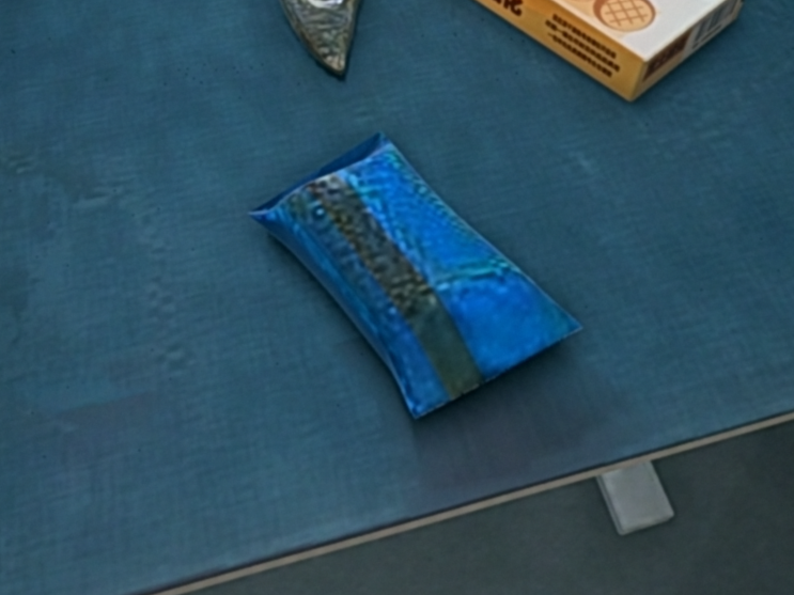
- Tell me if the blue snack packet near (463, 334) would slide into a 10 centimetres opening without touching the sides. True or false?
= True
- Range to the blue snack packet near (463, 334) in centimetres?
= 21.9
